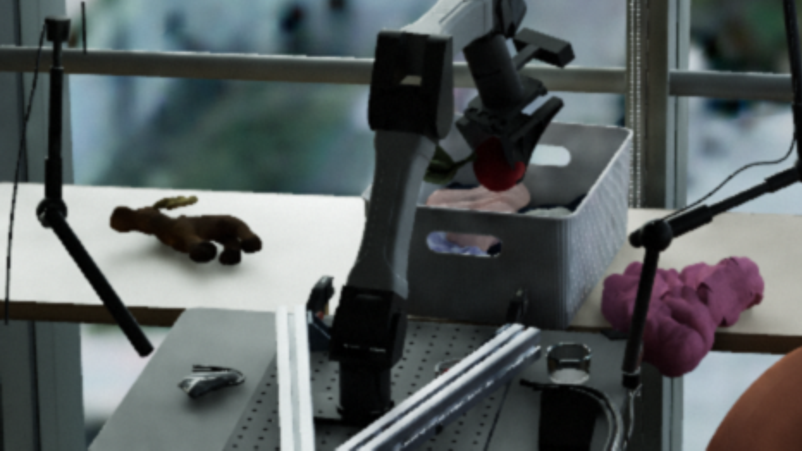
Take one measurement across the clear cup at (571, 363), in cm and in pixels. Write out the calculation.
True size ≈ 5.3 cm
Edge pixels: (547, 363), (590, 363)
Size in pixels = 590 - 547 = 43 px
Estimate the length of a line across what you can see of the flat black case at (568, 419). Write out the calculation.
True size ≈ 6.7 cm
Edge pixels: (539, 419), (595, 419)
Size in pixels = 595 - 539 = 56 px
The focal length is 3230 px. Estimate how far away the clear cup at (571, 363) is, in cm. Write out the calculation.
Depth = focal length · true size / size in pixels = 3230 · 5.3 / 43 = 398.1 cm
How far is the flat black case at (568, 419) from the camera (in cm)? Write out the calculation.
Depth = focal length · true size / size in pixels = 3230 · 6.7 / 56 = 386.4 cm
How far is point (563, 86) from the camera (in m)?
4.668
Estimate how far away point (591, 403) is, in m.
3.904
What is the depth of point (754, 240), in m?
4.515
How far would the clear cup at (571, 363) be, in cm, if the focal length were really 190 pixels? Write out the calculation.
Depth = focal length · true size / size in pixels = 190 · 5.3 / 43 = 23.4 cm
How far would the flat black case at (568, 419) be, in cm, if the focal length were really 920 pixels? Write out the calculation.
Depth = focal length · true size / size in pixels = 920 · 6.7 / 56 = 110.1 cm
